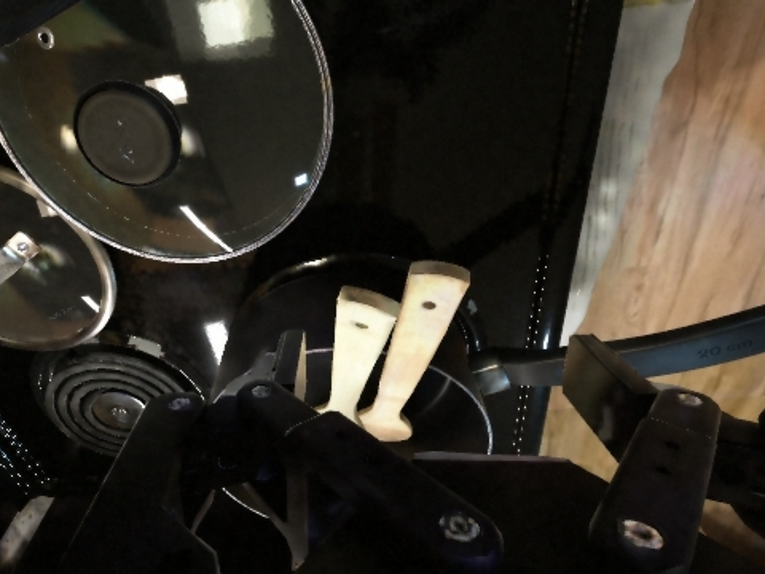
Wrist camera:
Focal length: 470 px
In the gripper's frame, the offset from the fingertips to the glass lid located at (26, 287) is 10.9 inches to the left, 1.7 inches down and 7.1 inches forward.
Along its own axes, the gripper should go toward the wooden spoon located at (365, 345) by 0.7 inches to the left and 1.1 inches down.
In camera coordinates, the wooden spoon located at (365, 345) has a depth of 9.2 inches.
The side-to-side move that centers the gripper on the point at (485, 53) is 2.1 inches to the right.
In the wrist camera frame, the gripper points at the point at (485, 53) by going up.
